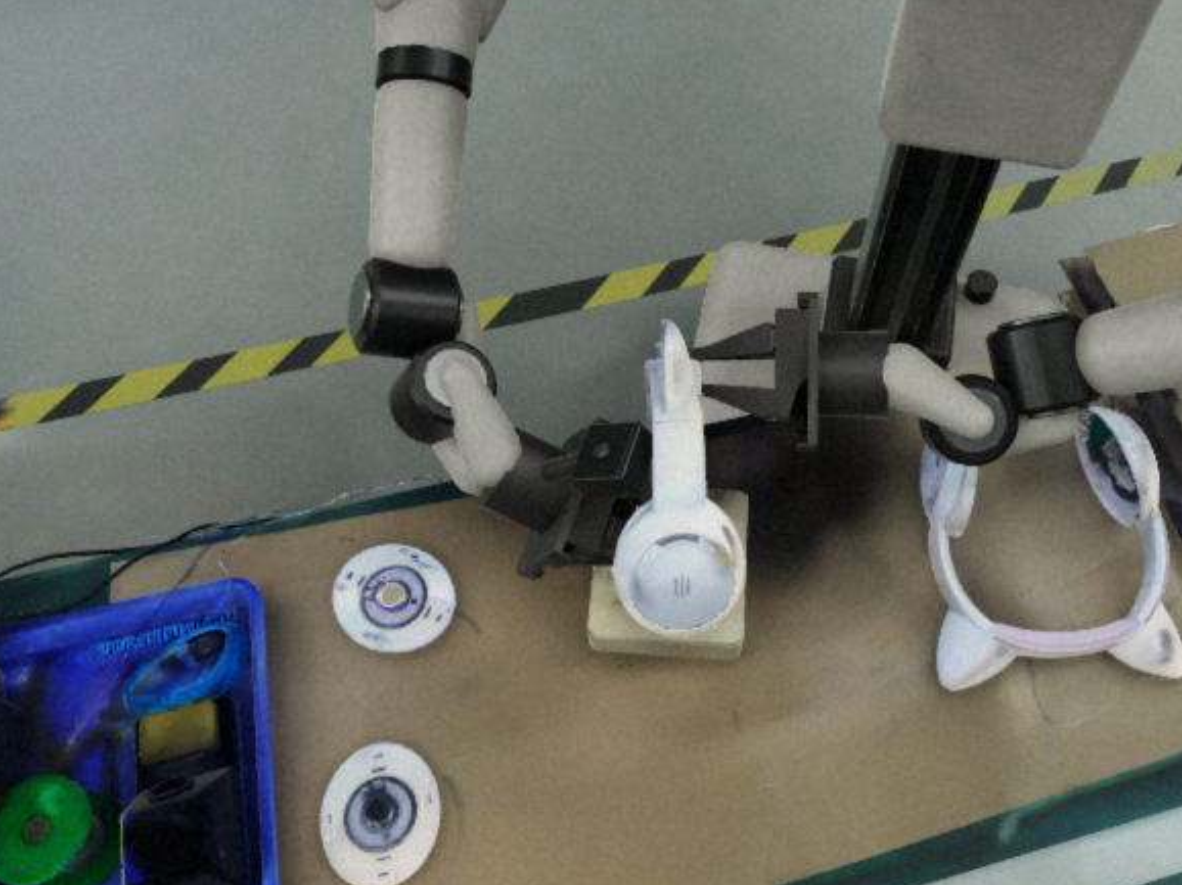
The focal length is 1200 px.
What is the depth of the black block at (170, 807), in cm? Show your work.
Real span ≈ 7.7 cm
Endpoints: (122, 812), (249, 801)
Apparent span = √((249 - 122)² + (812 - 801)²) = 127 px
Distance from the camera = focal length · real span / apparent span = 1200 · 7.7 / 127 = 72.8 cm
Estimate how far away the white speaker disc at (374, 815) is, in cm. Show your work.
Real span ≈ 7.6 cm
Endpoints: (321, 815), (439, 815)
Apparent span = 439 - 321 = 118 px
Distance from the camera = focal length · real span / apparent span = 1200 · 7.6 / 118 = 77.3 cm
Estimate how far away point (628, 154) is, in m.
1.960
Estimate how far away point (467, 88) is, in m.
0.813
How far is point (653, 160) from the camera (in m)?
1.955
